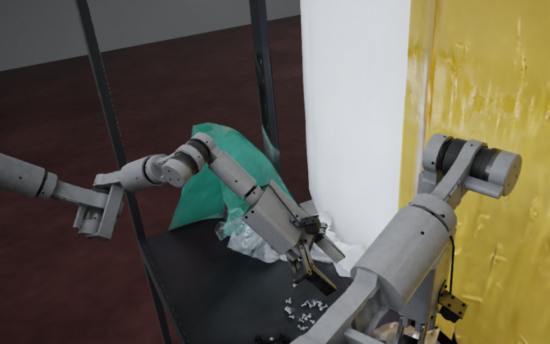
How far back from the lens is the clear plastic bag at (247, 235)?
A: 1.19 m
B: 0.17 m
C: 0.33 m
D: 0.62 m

A

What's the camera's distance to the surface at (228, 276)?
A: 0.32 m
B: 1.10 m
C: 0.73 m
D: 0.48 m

B

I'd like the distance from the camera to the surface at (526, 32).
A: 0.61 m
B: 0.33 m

A

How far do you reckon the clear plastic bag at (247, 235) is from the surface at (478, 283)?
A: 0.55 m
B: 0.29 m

A

